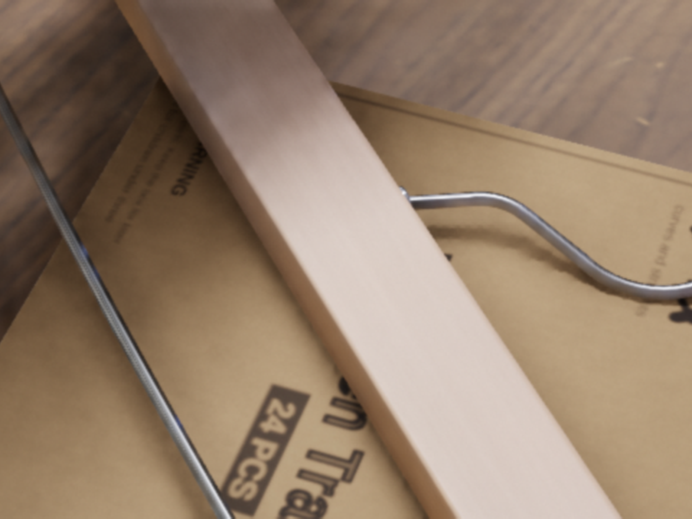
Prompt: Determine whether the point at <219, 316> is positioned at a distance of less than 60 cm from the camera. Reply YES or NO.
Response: YES

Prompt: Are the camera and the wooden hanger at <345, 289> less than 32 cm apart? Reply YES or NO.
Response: NO

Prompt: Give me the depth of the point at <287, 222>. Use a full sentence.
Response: The picture puts the point at <287, 222> at a depth of 49.8 cm.

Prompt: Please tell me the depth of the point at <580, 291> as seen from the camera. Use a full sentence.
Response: Relative to the camera, the point at <580, 291> sits at a depth of 50.5 cm.

